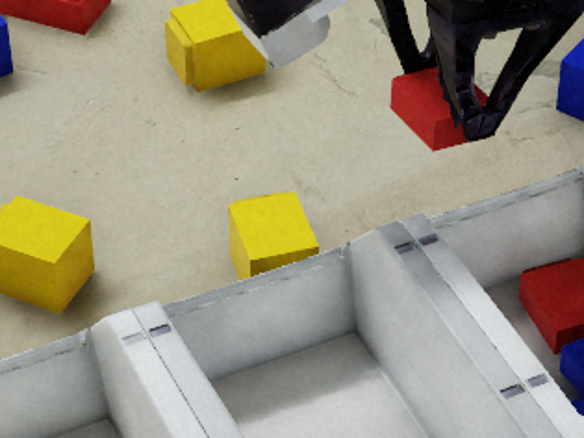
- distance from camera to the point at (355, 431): 86.7 cm
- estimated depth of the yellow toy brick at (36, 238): 91.5 cm
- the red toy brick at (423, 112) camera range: 88.0 cm
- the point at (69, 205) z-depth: 97.9 cm
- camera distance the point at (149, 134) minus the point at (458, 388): 20.1 cm
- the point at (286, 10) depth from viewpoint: 81.0 cm
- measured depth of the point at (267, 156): 100.4 cm
